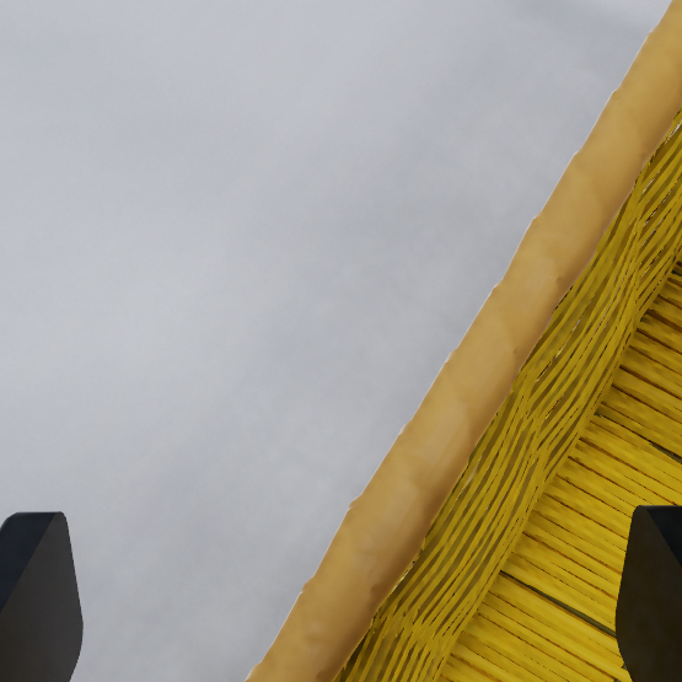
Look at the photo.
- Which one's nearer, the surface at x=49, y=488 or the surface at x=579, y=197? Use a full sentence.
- Measured from the camera, the closer of the surface at x=49, y=488 and the surface at x=579, y=197 is the surface at x=579, y=197.
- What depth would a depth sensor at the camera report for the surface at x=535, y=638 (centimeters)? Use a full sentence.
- The depth at the surface at x=535, y=638 is 18.8 centimetres.
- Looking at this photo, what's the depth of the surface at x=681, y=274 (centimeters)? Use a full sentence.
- Measured from the camera, the surface at x=681, y=274 is 21.4 centimetres away.
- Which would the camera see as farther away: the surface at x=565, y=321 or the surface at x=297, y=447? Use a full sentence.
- Comparing the surface at x=565, y=321 with the surface at x=297, y=447, the object at greater depth is the surface at x=297, y=447.
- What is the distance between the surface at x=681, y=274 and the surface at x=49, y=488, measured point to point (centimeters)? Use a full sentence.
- A straight line from the surface at x=681, y=274 to the surface at x=49, y=488 would be 17.1 centimetres long.
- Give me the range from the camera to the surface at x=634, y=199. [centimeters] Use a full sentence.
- The distance between the lens and the surface at x=634, y=199 is 17.0 centimetres.
